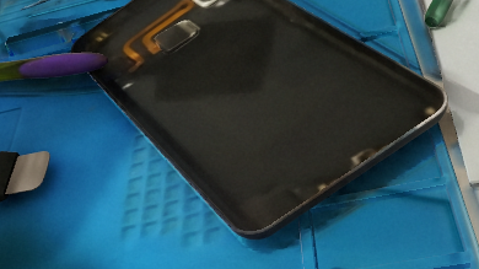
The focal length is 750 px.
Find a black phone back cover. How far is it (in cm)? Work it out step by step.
Location: (318, 103)
Edge pixels: (169, 161), (324, 19)
Span in the image = sqrt((324 - 169)^2 + (161 - 19)^2) = 210 px
Physical span ≈ 8.5 cm
Distance from the camera = focal length * physical span / span in the image = 750 * 8.5 / 210 = 30.4 cm
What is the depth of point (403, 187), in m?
0.242
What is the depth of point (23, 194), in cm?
31.0
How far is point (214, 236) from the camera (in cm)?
25.7
